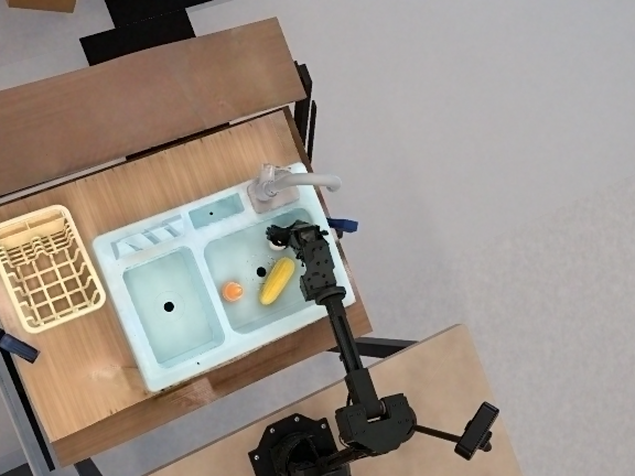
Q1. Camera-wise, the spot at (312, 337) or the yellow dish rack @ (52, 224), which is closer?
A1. yellow dish rack @ (52, 224)

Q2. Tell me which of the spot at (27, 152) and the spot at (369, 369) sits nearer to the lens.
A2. spot at (27, 152)

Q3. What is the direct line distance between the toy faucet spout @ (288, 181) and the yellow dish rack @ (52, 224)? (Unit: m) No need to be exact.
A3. 0.4

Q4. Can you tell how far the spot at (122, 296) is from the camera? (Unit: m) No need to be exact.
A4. 1.3

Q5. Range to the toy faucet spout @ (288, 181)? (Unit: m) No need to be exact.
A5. 1.3

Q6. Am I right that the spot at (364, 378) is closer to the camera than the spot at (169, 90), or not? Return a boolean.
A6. True

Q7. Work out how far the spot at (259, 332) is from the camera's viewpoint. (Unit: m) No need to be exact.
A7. 1.4

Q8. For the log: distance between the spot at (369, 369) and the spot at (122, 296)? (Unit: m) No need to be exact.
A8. 0.5

